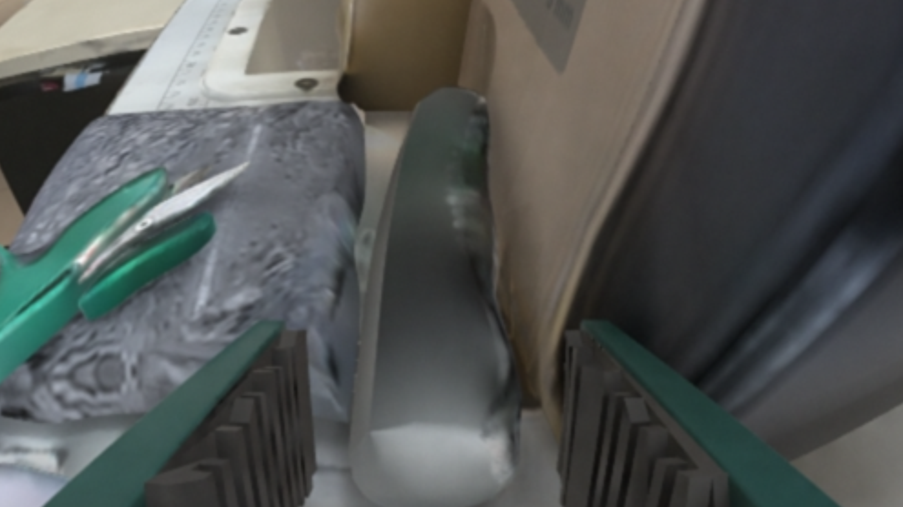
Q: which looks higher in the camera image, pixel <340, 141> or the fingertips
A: pixel <340, 141>
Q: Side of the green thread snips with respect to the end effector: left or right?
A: left
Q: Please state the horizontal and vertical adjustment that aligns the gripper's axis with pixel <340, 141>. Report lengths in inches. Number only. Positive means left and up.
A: [1.0, 1.6]
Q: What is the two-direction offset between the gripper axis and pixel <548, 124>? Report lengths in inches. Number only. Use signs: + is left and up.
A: [-0.9, 1.7]
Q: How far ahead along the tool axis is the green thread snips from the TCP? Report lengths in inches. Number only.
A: 1.1
